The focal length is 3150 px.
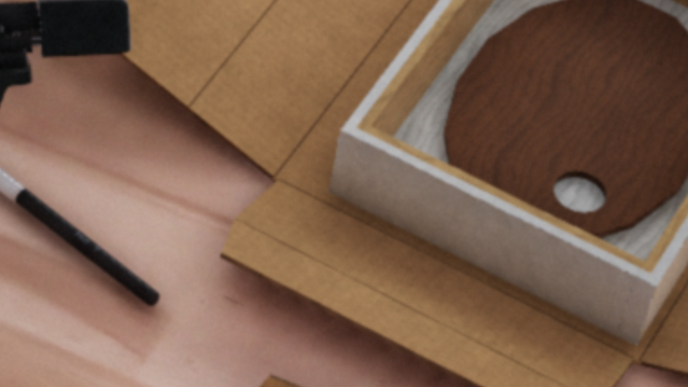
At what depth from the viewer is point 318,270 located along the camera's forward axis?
1353mm

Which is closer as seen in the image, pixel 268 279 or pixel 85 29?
pixel 85 29

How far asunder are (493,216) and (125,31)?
210 millimetres

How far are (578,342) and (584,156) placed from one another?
0.104 m

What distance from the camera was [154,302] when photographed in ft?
4.431

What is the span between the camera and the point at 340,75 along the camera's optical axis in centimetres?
145.1

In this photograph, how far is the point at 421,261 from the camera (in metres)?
1.384

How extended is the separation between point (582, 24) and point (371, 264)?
188 mm

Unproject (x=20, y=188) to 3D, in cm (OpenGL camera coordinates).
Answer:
(-14.2, 0.2, -137.6)

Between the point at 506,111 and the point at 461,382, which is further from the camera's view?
the point at 506,111

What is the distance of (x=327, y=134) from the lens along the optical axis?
1.429 metres

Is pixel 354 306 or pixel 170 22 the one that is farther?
pixel 170 22

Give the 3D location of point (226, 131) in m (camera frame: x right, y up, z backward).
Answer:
(-0.053, 0.028, -1.408)

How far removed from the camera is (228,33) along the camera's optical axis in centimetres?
143.4

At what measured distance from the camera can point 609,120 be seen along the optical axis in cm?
144.7

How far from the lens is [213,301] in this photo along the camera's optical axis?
1362 millimetres

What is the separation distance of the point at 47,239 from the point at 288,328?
4.43 inches
